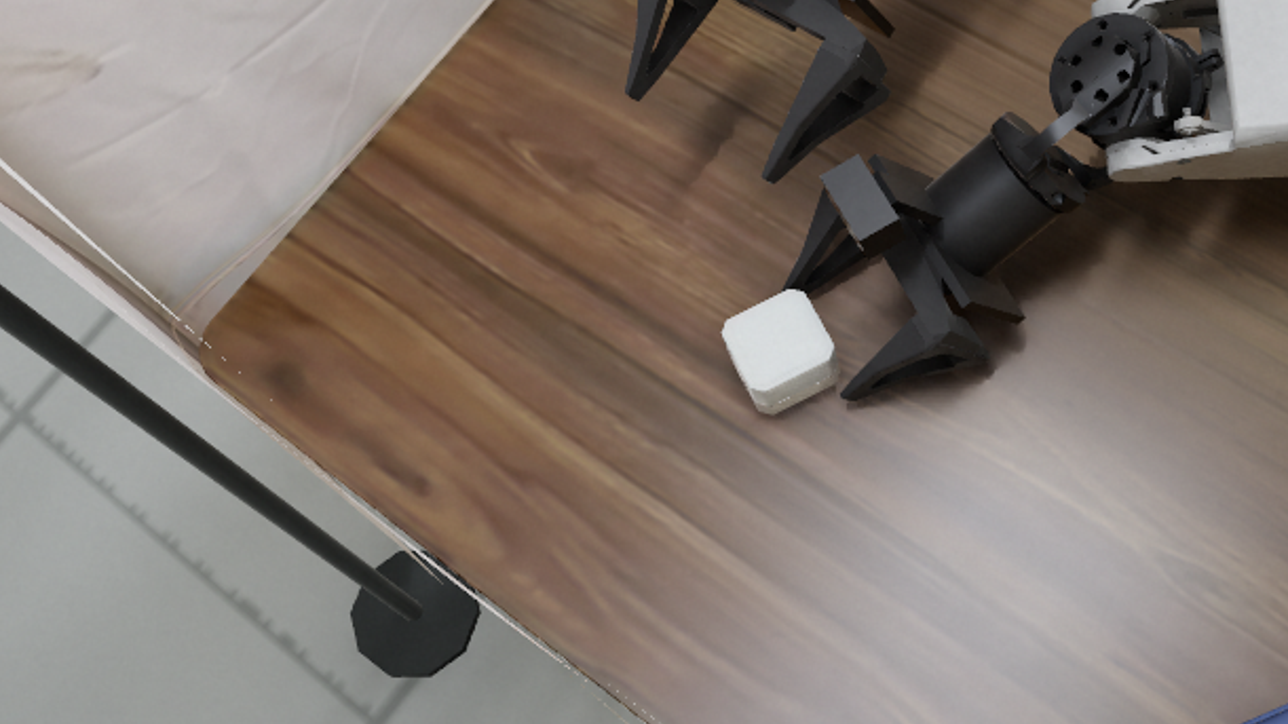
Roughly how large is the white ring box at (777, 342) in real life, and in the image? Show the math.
Physical size ≈ 6.1 cm
Edge pixels: (758, 304), (806, 398)
Size in the image = √((806 - 758)² + (398 - 304)²) = 106 px
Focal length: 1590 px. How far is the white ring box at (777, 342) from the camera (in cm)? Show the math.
Distance = focal length × physical size / size in the image = 1590 × 6.1 / 106 = 91.5 cm
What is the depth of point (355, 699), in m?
1.65
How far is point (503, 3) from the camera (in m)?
1.05
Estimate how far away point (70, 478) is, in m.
1.82
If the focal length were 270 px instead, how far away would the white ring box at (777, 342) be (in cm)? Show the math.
Distance = focal length × physical size / size in the image = 270 × 6.1 / 106 = 15.5 cm
